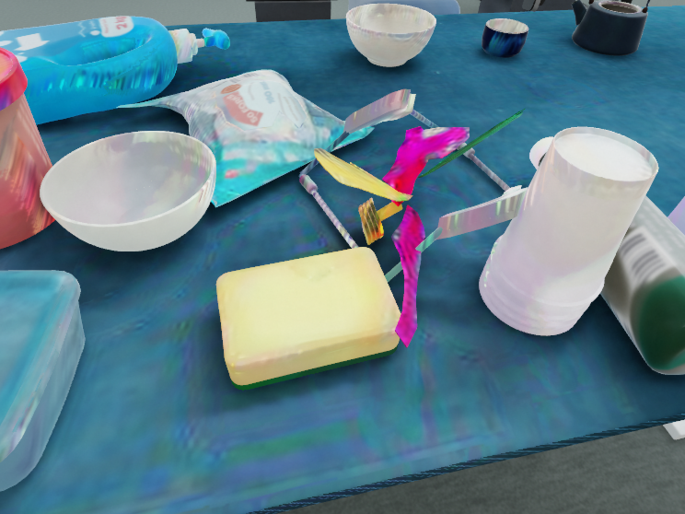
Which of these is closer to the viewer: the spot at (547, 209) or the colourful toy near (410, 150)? The spot at (547, 209).
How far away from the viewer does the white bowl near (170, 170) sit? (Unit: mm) Approximately 389 millimetres.
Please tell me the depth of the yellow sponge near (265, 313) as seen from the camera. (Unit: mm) Approximately 276 millimetres.
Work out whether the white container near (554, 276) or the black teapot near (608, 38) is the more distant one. The black teapot.
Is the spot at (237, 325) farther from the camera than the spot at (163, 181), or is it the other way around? The spot at (163, 181).
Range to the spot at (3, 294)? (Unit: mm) Approximately 255 millimetres.
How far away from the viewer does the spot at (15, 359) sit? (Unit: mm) Approximately 227 millimetres.
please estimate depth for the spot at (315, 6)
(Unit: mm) Approximately 818 millimetres.
